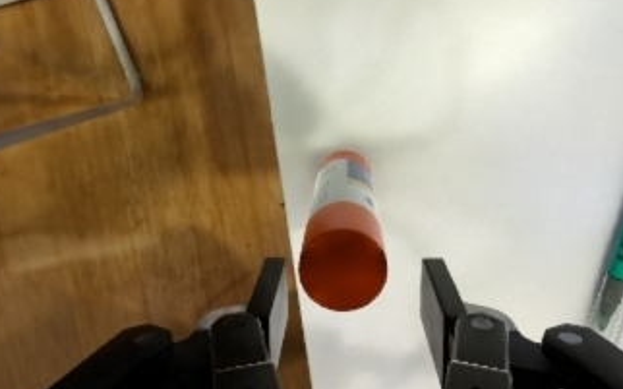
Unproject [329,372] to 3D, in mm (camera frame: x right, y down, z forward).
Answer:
(12, 96, 288)

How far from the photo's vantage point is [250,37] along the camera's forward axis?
0.940m

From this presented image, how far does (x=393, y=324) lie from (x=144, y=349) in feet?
0.602

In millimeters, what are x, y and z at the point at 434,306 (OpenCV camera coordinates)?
(35, 31, 142)

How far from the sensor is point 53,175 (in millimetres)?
1057

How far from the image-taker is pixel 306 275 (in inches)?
6.05

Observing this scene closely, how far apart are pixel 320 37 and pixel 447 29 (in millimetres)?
61

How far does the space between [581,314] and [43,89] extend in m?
1.029

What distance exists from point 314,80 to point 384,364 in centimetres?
15.9

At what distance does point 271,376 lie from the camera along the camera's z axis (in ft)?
0.323

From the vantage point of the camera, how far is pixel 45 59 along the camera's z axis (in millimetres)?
983

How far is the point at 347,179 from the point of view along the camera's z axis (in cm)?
19.8

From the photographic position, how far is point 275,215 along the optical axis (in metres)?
1.050

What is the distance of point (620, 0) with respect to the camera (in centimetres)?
21.5

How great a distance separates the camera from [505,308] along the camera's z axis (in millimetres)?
268

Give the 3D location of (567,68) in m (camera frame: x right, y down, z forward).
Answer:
(0.123, -0.061, 0.227)
